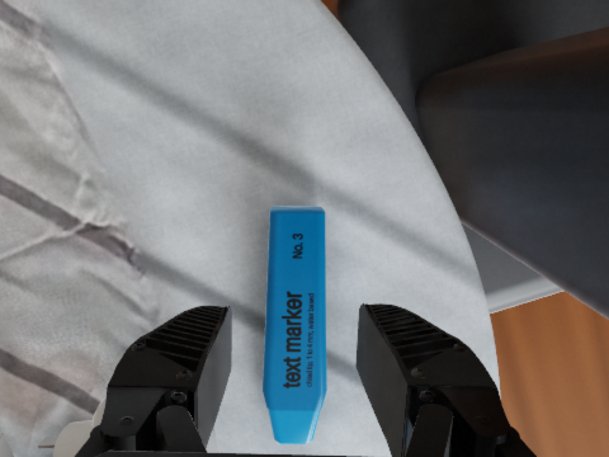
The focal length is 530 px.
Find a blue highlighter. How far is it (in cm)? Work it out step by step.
Pixel: (294, 366)
Endpoints: (294, 205), (294, 410)
Size in the image = 410 - 205 = 205 px
Actual size ≈ 8.3 cm
Distance = focal length · actual size / size in the image = 530 · 8.3 / 205 = 21.5 cm
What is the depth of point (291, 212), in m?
0.197
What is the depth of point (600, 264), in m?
0.315
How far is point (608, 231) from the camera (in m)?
0.294
